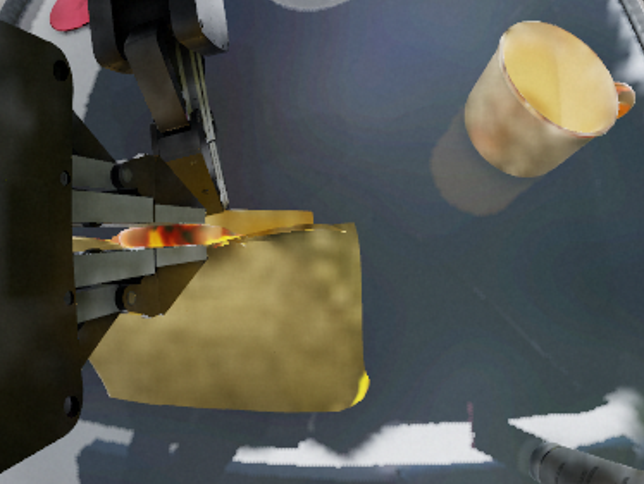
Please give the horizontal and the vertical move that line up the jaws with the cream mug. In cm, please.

21.7 to the right / 10.6 up

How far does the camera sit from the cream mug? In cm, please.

30.2

